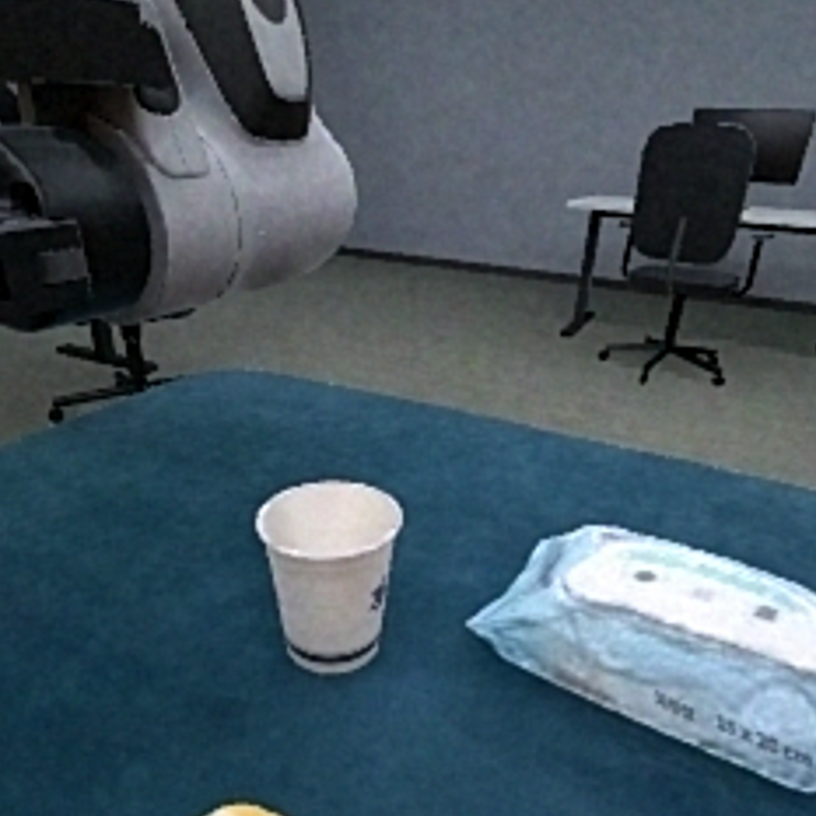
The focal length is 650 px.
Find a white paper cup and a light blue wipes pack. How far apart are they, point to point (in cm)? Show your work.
White paper cup: pixel (330, 527), depth ≈ 37.3 cm
Light blue wipes pack: pixel (684, 670), depth ≈ 31.6 cm
Difference across the image ≈ 19.0 cm
Depth difference = 37.3 - 31.6 = 5.7 cm
Straight-line distance = √(difference across the image² + depth difference²) = √(19.0² + 5.7²) = 19.8 cm
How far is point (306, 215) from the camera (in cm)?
35.0
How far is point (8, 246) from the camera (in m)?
0.186
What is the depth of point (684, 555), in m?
0.369
